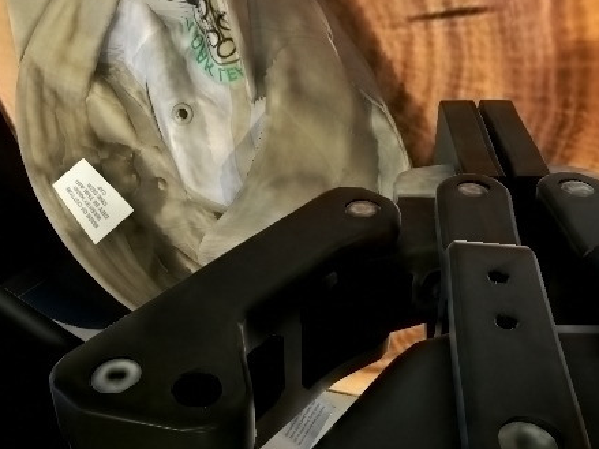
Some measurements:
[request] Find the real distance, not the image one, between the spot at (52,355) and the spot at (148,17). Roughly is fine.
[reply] Approx. 18 cm
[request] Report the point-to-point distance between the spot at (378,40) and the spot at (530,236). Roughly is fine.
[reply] Approx. 17 cm
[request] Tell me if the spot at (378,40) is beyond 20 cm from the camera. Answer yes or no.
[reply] Yes
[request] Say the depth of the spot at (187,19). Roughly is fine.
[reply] Approx. 31 cm
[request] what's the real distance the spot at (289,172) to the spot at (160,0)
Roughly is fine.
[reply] Approx. 12 cm
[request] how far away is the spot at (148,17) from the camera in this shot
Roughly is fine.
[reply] Approx. 32 cm
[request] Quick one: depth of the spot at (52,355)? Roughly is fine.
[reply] Approx. 40 cm
